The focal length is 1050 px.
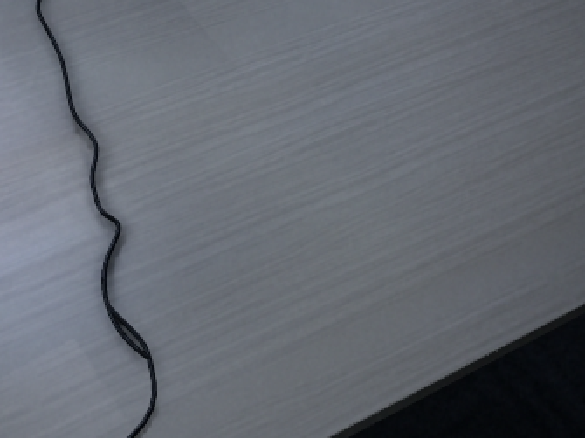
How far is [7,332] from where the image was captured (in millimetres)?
757

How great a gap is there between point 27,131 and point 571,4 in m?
0.55

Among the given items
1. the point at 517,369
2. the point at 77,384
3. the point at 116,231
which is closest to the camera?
the point at 77,384

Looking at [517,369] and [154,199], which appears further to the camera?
[517,369]

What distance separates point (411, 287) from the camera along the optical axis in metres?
0.84

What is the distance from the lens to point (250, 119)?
902 mm

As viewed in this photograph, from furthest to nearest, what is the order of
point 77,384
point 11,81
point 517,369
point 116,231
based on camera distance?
point 517,369 → point 11,81 → point 116,231 → point 77,384

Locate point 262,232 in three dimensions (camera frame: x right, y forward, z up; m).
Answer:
(-0.024, 0.841, -0.011)

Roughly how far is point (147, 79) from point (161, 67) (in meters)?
0.02

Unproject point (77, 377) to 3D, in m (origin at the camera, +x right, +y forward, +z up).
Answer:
(-0.154, 0.747, -0.114)

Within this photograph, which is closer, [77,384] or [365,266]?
[77,384]

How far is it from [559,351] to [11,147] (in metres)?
1.12

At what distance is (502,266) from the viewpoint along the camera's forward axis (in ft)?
2.83

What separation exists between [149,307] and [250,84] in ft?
0.79

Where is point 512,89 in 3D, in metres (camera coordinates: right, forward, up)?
(0.199, 0.970, 0.118)

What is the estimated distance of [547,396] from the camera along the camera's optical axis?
1.66 meters

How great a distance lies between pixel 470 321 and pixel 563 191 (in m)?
0.16

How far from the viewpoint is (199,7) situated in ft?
3.16

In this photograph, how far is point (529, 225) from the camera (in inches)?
34.99

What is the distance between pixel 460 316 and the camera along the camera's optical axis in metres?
0.83

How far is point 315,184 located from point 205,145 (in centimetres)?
9.8

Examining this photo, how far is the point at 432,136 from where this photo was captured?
3.033 feet

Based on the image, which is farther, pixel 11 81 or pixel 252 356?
pixel 11 81
